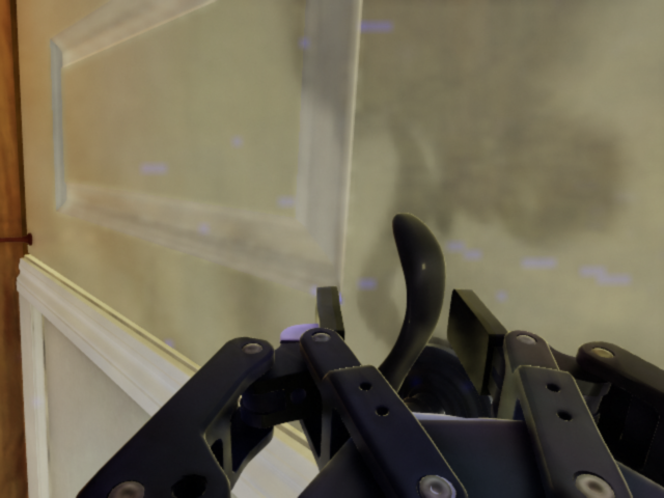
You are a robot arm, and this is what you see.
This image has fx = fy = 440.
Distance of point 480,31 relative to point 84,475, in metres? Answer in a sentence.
Measured point to point, point 84,475 and point 480,31 are 0.786 metres apart.
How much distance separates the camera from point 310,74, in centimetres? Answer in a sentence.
The camera is separated from point 310,74 by 28.3 centimetres.
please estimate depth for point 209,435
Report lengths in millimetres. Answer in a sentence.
The distance from the camera to point 209,435 is 88 millimetres.
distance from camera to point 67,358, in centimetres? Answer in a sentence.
In this image, the depth of point 67,358 is roughly 69.0 centimetres.
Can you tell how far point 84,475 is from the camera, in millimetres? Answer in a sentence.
Measured from the camera, point 84,475 is 674 millimetres away.
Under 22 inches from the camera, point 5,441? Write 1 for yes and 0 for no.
0
